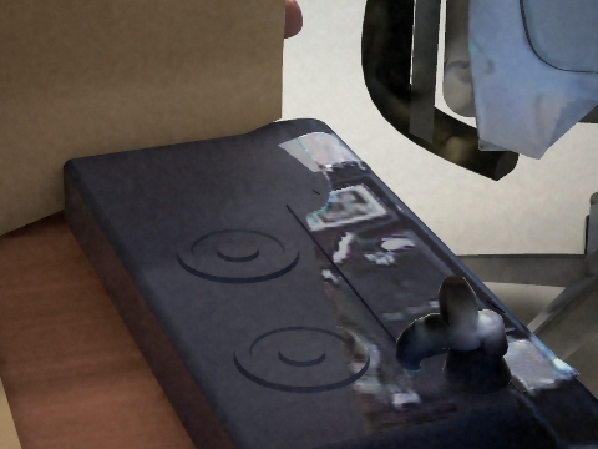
Input: Under 30 inches from the camera, point x=8, y=321? (Y/N)
Output: N.
Input: What's the distance to point x=198, y=30 from the camera position? Tell me briefly.
Output: Estimated at 43.2 inches.
Input: Could you work out the distance between point x=302, y=190 and point x=324, y=147? Answer in a sentence.
Output: It comes to 2.4 inches.
Input: Between point x=145, y=342 and point x=248, y=294, how far is it? Answer in a sentence.
Output: The distance is about 2.5 inches.
